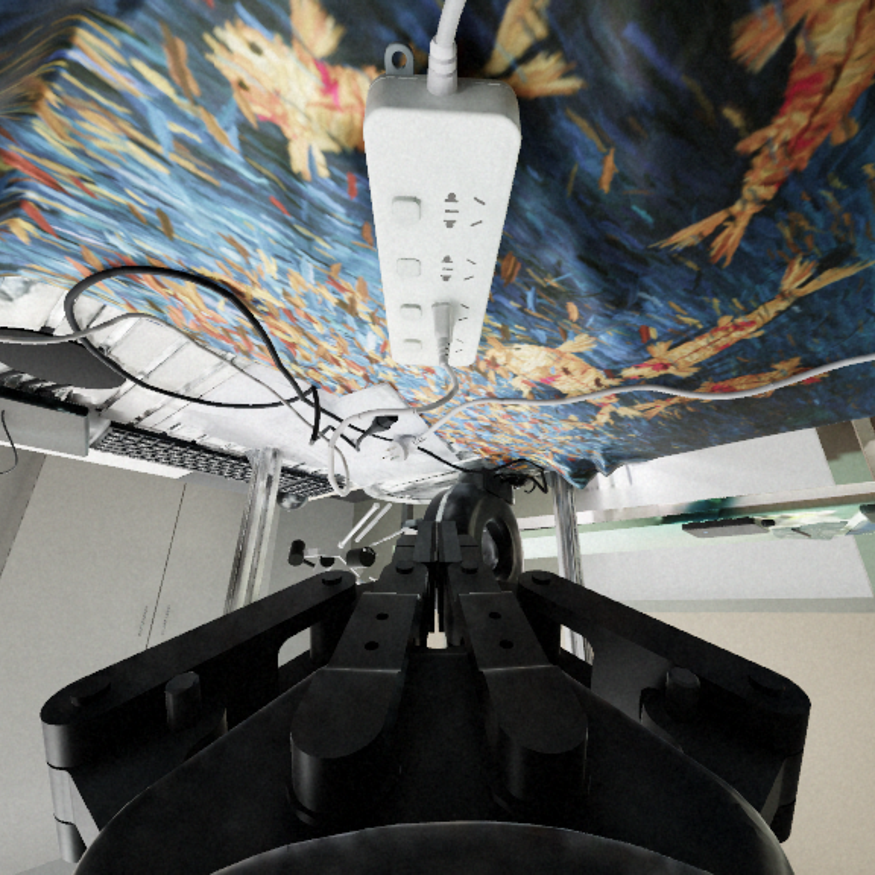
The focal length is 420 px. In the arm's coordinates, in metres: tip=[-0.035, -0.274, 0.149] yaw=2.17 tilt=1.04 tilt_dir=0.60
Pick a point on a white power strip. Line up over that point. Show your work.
White power strip: at (438, 204)
Going straight down, the gripper lands at: (439, 195)
Error right in the image: about 0.000 m
Error up in the image: about -0.005 m
Image right, in the arm's axes = (cos(yaw), sin(yaw)) = (cos(2.17), sin(2.17)) = (-0.564, 0.826)
Image up, in the arm's axes = (-sin(yaw), cos(yaw)) = (-0.826, -0.564)
Move = error right * image right + error up * image up = 0.000 * (-0.564, 0.826) + (-0.005) * (-0.826, -0.564) = (0.004, 0.003) m
Goal = tip + move = (-0.035, -0.274) + (0.004, 0.003) = (-0.031, -0.271) m
Distance to move = sqrt(0.004^2 + 0.003^2) = 0.005 m
Lined up already (within 0.02 m)? 0.005 < 0.02, so yes
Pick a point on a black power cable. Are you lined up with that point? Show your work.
Black power cable: at (316, 404)
Going straight down, the gripper lands at: (439, 195)
Error right in the image: about -0.126 m
Error up in the image: about -0.246 m
Image right, in the arm's axes = (cos(yaw), sin(yaw)) = (cos(2.17), sin(2.17)) = (-0.564, 0.826)
Image up, in the arm's axes = (-sin(yaw), cos(yaw)) = (-0.826, -0.564)
Move = error right * image right + error up * image up = -0.126 * (-0.564, 0.826) + (-0.246) * (-0.826, -0.564) = (0.274, 0.035) m
Goal = tip + move = (-0.035, -0.274) + (0.274, 0.035) = (0.239, -0.239) m
Distance to move = sqrt(0.274^2 + 0.035^2) = 0.276 m
Lined up (within 0.02 m)? 0.276 >= 0.02, so no
